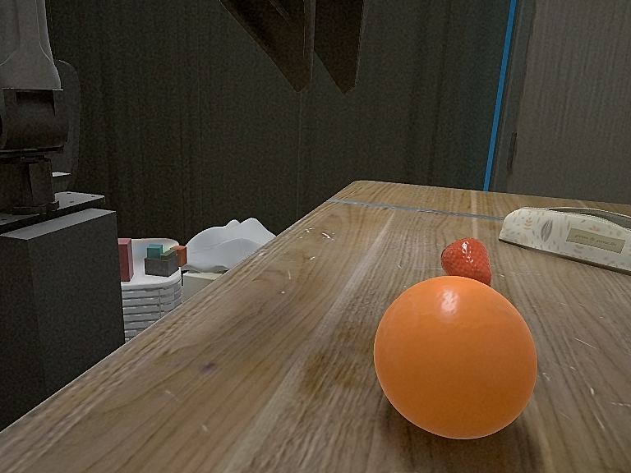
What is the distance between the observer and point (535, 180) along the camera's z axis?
2.02 meters

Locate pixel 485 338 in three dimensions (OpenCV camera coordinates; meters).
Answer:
(0.071, 0.043, 0.204)

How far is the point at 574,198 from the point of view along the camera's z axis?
78.86 inches

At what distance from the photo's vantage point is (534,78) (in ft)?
6.33

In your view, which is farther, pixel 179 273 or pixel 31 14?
pixel 179 273

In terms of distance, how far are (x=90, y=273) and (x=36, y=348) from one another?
0.342ft

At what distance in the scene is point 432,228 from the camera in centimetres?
61.1

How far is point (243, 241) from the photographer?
155.2 cm

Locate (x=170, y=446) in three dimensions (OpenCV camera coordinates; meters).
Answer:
(-0.065, 0.095, 0.219)

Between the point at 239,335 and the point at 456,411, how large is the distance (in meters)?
0.16

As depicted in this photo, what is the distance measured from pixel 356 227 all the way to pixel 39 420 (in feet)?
1.38

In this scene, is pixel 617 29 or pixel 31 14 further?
pixel 617 29

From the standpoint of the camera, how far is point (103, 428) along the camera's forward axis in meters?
0.23

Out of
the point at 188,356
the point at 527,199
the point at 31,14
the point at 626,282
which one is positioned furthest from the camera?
the point at 527,199

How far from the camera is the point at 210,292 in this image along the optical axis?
0.39 m

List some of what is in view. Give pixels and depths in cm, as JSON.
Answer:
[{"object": "orange", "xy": [434, 368], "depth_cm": 20.3}, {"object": "white pencil case", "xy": [564, 236], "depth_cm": 51.4}]

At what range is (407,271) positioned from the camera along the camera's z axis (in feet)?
1.49

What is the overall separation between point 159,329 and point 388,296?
178 mm
